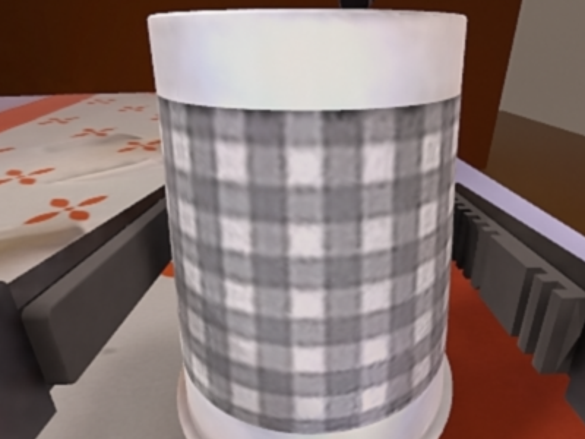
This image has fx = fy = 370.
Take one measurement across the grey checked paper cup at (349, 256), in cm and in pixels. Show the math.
Physical size: about 5.2 cm
Edge pixels: (172, 256), (451, 256)
Size in the image = 451 - 172 = 279 px
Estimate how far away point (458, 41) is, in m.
0.056
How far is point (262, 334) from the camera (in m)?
0.062
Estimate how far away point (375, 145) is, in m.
0.051
